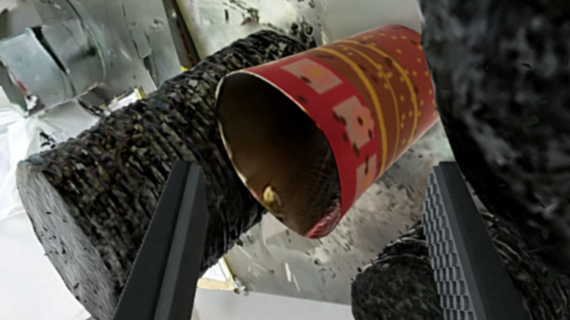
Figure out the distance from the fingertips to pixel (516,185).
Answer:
Roughly 5.7 inches.
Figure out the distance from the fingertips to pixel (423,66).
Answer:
Roughly 17.2 inches.
